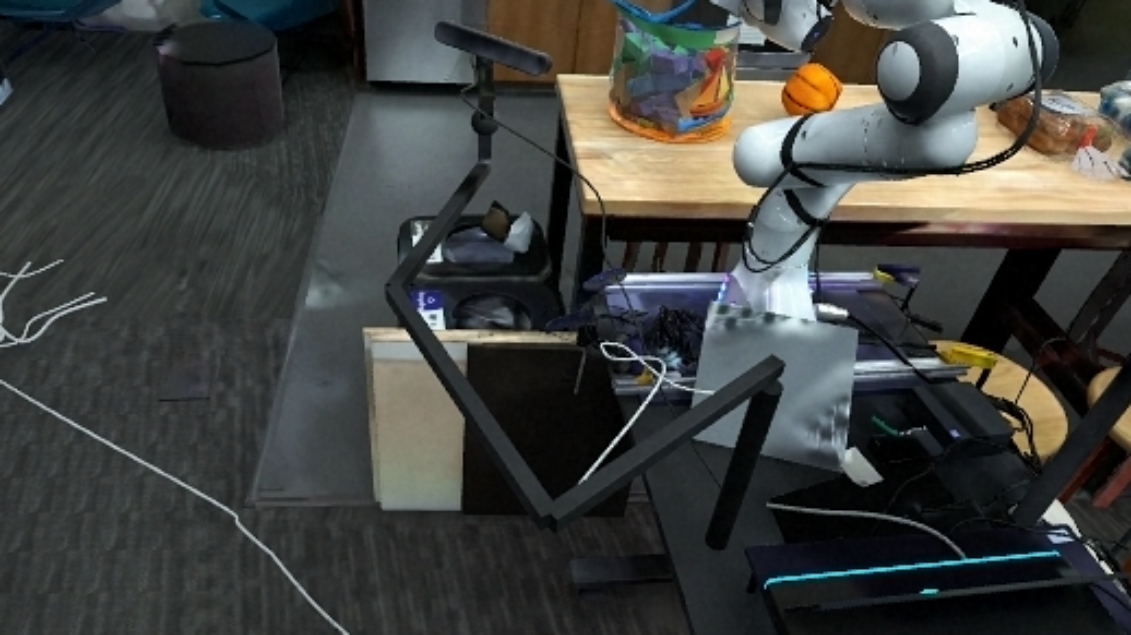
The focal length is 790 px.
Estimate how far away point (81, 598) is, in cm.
185.1
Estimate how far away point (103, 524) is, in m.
2.012
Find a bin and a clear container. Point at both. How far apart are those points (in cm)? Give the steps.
Bin: pixel (481, 247), depth ≈ 215.2 cm
Clear container: pixel (653, 46), depth ≈ 167.3 cm
Difference in the image plane ≈ 56.1 cm
Depth difference = 215.2 - 167.3 = 47.9 cm
Total distance = √(difference in the image plane² + depth difference²) = √(56.1² + 47.9²) = 73.8 cm
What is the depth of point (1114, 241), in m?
1.731
